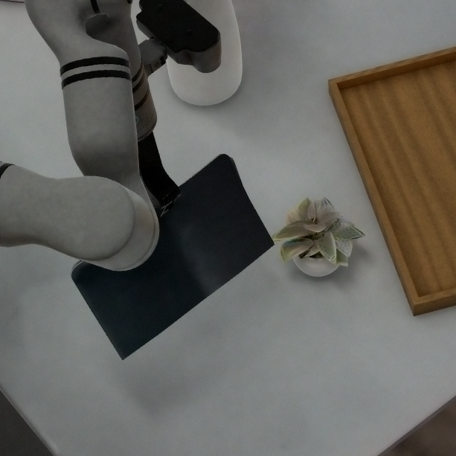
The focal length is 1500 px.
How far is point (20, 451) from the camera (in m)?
2.208
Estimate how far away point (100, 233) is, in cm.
117.4
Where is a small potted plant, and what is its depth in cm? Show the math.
Position in the image: (318, 233)
Edges: (298, 267), (337, 210)
Apparent size = √((337 − 298)² + (267 − 210)²) = 69 px
Physical size ≈ 7.9 cm
Depth = focal length × physical size ÷ apparent size = 1500 × 7.9 ÷ 69 = 171.7 cm
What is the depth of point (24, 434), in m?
2.222
